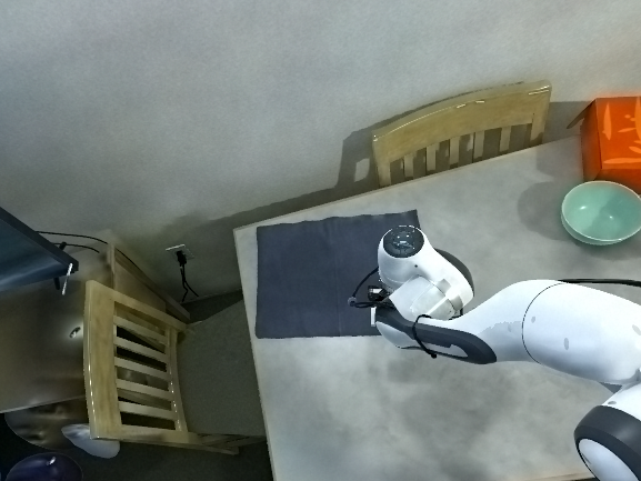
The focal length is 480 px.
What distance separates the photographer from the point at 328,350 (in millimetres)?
1189

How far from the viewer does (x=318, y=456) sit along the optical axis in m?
1.08

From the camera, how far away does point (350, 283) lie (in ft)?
4.13

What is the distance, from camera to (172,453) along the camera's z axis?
5.932 feet

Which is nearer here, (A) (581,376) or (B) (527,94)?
(A) (581,376)

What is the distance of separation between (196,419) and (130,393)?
0.752ft

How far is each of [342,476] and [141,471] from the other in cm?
114.7

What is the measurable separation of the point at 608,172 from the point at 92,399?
128.5 cm

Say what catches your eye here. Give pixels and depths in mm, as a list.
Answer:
- mint green bowl (616, 219): 1259 mm
- wooden chair (460, 113): 1326 mm

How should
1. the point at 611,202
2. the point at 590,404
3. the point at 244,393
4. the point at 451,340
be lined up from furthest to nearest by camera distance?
the point at 244,393
the point at 611,202
the point at 590,404
the point at 451,340

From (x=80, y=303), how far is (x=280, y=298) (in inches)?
25.41

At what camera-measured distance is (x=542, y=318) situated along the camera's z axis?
2.105 ft

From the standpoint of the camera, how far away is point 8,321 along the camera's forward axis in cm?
135.5

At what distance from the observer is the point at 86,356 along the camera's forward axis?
1.09 metres

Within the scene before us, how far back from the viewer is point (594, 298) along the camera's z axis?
62.2 cm

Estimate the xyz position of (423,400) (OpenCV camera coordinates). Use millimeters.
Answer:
(206, 366, 1119)

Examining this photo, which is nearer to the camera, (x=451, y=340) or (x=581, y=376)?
(x=581, y=376)

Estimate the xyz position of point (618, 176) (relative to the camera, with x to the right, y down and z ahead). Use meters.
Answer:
(0.623, -0.130, 1.239)
